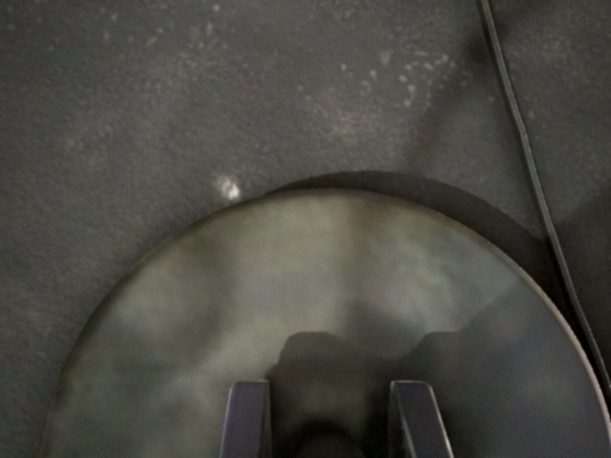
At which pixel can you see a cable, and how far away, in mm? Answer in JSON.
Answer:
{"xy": [525, 156], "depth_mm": 149}

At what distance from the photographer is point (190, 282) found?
0.120 m

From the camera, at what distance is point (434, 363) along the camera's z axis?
118 mm

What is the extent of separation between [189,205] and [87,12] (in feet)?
0.210

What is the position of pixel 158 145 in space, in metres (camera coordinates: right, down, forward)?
(-0.040, -0.023, 0.151)

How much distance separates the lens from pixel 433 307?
0.120 meters

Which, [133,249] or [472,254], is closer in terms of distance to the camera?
[472,254]

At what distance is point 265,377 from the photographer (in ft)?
0.382

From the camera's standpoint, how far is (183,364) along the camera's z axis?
0.117 m

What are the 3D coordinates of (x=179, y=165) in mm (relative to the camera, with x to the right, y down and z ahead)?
(-34, -17, 150)

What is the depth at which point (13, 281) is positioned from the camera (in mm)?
143

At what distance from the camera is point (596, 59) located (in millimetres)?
159

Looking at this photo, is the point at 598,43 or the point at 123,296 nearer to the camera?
the point at 123,296

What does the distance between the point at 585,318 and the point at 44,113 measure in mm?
155

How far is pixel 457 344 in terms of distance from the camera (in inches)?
4.66

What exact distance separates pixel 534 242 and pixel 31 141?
138 millimetres
